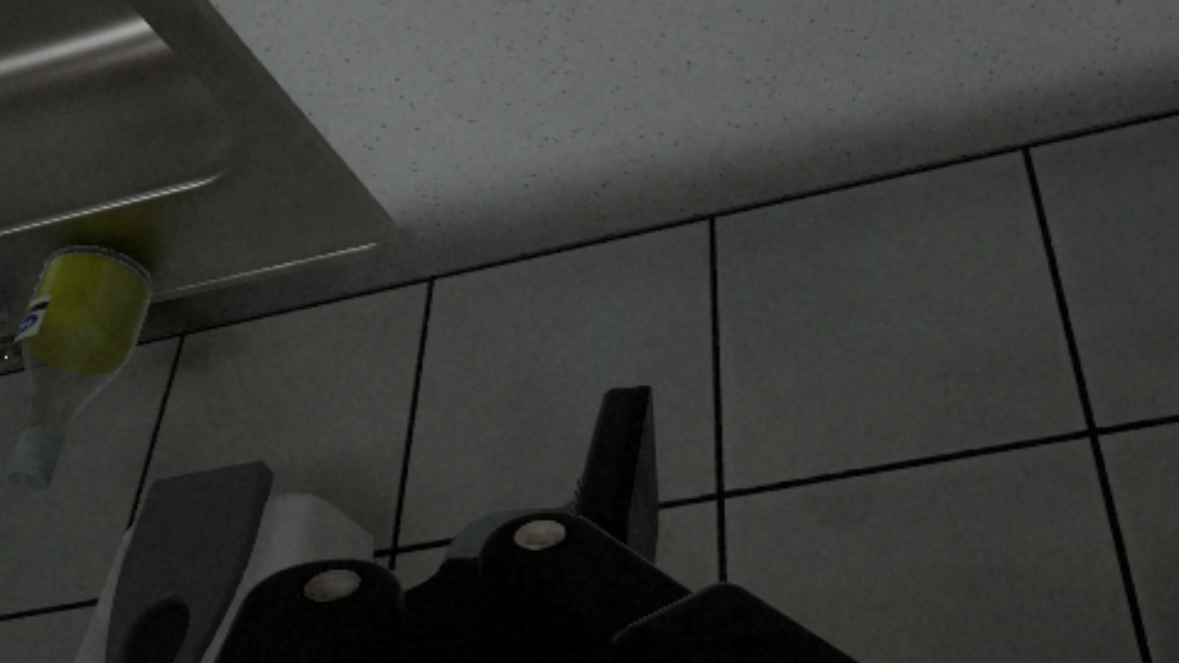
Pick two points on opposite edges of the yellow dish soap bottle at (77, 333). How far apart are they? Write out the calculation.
Real size ~ 15.7 cm
Endpoints: (17, 486), (111, 250)
Size in the image = sqrt((111 - 17)**2 + (486 - 250)**2) = 254 px
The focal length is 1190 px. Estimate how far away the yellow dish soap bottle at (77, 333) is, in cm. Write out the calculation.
Depth = focal length * real size / size in the image = 1190 * 15.7 / 254 = 73.6 cm
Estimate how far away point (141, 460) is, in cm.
79.4
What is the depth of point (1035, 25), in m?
0.652
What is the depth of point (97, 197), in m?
0.746
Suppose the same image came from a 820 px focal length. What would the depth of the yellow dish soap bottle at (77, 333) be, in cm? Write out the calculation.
Depth = focal length * real size / size in the image = 820 * 15.7 / 254 = 50.7 cm
